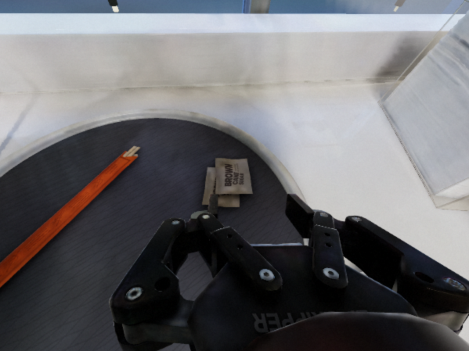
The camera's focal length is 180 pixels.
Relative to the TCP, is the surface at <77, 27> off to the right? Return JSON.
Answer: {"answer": false}
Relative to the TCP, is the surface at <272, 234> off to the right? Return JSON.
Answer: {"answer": true}
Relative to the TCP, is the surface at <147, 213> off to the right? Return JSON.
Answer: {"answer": false}
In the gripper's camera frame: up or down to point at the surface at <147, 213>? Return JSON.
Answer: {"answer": "down"}
